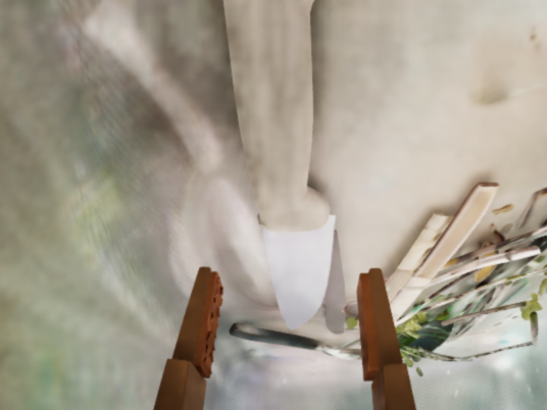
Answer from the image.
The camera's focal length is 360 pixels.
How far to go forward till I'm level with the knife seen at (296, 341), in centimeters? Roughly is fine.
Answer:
7 cm.
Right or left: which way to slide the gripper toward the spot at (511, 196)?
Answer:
Right.
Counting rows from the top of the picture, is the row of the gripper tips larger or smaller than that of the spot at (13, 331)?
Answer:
Smaller.
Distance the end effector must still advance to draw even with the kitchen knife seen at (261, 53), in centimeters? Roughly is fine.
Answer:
3 cm.
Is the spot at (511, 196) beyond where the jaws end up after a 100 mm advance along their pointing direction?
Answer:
No.
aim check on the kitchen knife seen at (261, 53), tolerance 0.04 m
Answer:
No.
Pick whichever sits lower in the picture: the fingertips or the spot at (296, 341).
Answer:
The spot at (296, 341).
